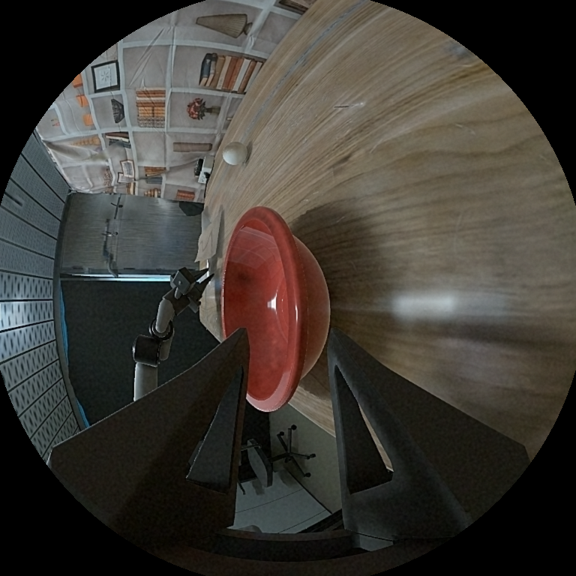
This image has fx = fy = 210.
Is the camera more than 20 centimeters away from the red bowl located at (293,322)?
no
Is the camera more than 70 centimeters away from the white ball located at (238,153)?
no
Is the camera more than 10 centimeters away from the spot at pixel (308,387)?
yes
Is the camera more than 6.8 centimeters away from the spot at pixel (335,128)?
yes
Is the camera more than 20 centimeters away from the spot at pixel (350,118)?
no
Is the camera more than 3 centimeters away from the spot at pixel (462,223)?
yes
